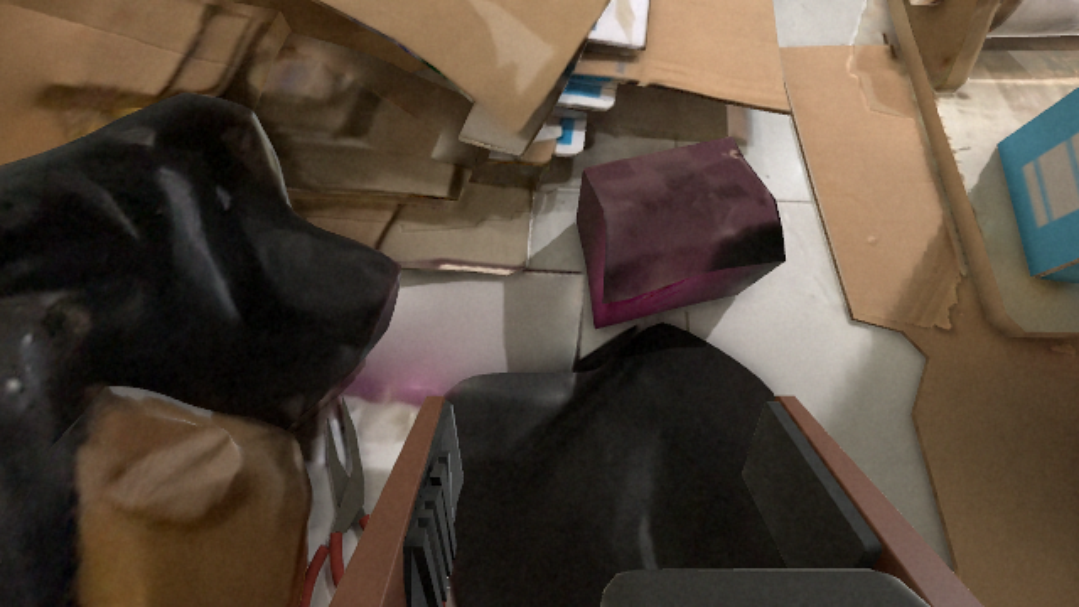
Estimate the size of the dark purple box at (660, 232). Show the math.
Physical size ≈ 15.5 cm
Endpoints: (582, 249), (777, 209)
Size in pixels = √((777 - 582)² + (249 - 209)²) = 199 px
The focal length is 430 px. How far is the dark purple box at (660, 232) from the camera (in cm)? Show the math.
Depth = focal length · physical size / size in pixels = 430 · 15.5 / 199 = 33.5 cm
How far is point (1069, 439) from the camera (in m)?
0.34
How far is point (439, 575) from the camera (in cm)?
8.2
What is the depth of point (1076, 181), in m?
0.35
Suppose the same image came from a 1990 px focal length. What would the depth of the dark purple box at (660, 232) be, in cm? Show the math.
Depth = focal length · physical size / size in pixels = 1990 · 15.5 / 199 = 155.0 cm
